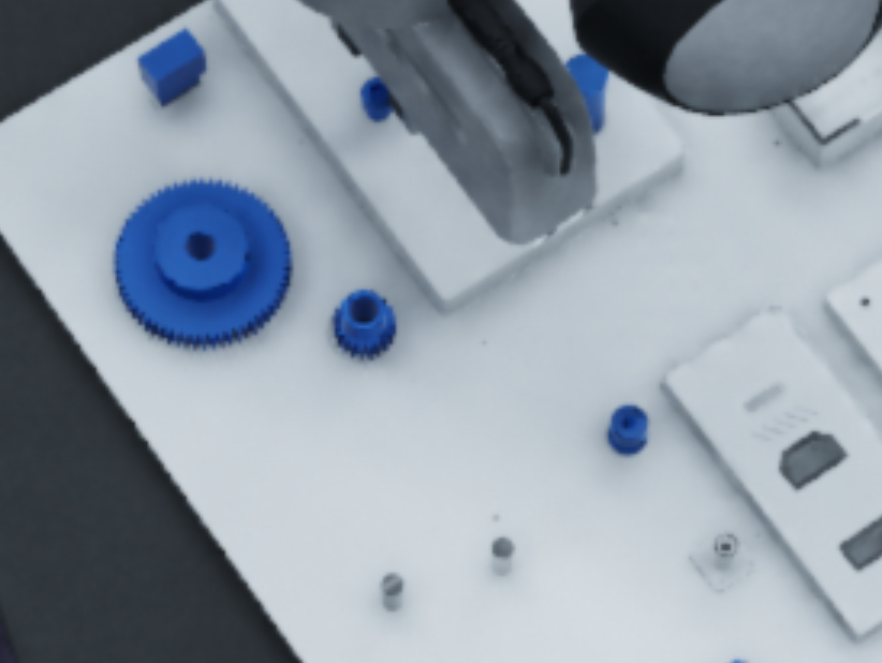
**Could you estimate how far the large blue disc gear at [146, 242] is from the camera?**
1.42 metres

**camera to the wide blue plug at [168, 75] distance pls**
1.42 metres

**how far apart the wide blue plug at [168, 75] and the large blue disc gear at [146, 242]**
0.06 metres

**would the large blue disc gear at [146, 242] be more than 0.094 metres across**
no

